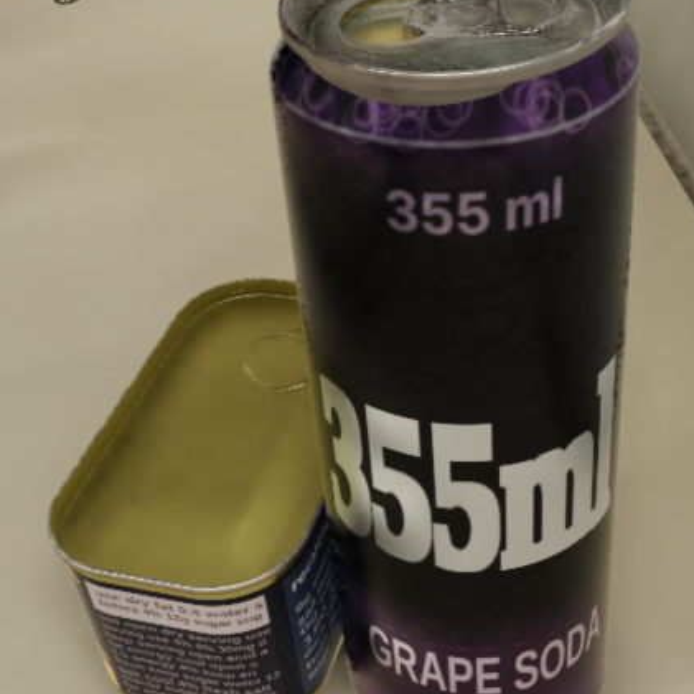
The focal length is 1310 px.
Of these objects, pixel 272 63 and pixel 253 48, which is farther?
pixel 253 48

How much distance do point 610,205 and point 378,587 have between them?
88 mm

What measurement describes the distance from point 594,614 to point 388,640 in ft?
0.131

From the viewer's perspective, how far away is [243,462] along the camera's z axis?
279mm

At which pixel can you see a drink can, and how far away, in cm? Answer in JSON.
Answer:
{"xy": [455, 310], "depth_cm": 19.6}

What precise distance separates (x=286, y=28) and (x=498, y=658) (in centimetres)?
12.3

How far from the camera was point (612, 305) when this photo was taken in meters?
0.209

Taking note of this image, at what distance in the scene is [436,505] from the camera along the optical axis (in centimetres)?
22.2

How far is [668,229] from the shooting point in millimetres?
421

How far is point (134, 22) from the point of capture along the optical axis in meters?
0.588

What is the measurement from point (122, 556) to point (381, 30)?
0.119m

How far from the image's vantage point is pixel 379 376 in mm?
209

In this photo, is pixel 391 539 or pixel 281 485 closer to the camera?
pixel 391 539

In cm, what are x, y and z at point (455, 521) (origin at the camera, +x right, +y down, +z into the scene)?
(1.8, 3.0, 22.3)

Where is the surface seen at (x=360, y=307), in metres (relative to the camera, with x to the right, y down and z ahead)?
(0.002, -0.006, 0.203)

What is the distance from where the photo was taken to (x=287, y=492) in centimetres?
27.2

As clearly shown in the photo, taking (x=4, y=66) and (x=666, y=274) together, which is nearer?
(x=666, y=274)

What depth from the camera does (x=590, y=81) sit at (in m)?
0.182
